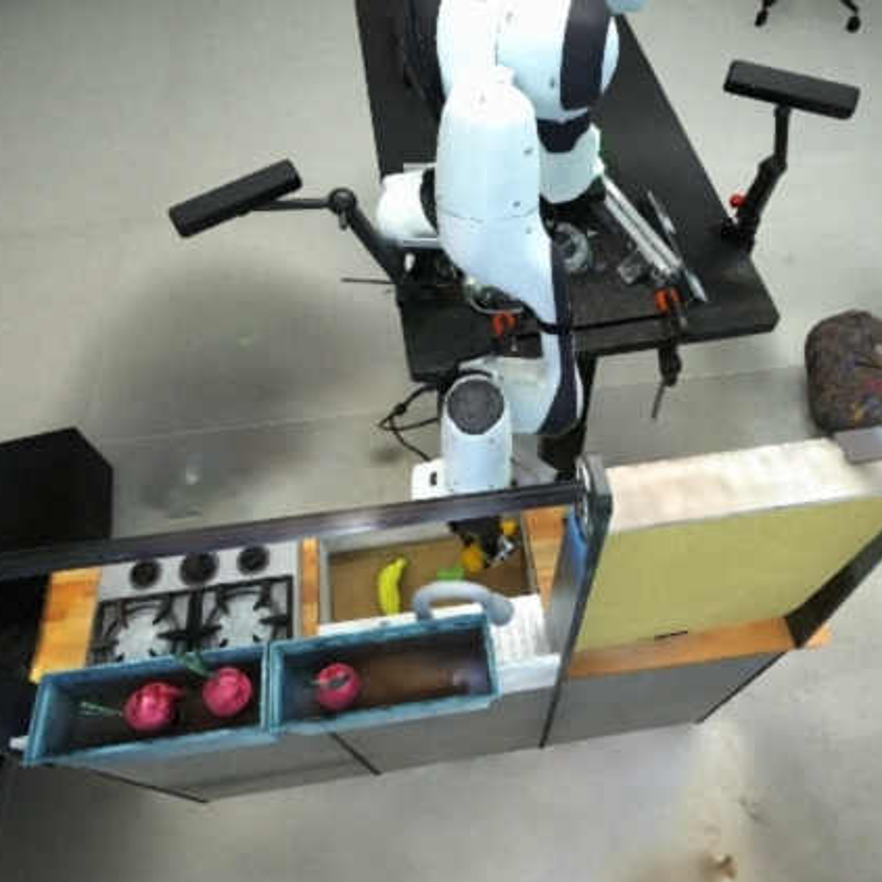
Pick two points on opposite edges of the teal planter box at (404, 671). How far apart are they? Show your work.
Physical span ≈ 26.3 cm
Edge pixels: (269, 691), (495, 658)
Span in pixels = √((495 - 269)² + (691 - 658)²) = 228 px
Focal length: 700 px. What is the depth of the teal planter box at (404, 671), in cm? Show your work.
Depth = focal length · physical span / span in pixels = 700 · 26.3 / 228 = 80.7 cm
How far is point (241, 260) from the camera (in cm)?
222.3
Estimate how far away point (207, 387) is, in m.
1.956
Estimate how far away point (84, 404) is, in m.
1.933
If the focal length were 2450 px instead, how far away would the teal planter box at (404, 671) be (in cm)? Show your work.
Depth = focal length · physical span / span in pixels = 2450 · 26.3 / 228 = 282.6 cm
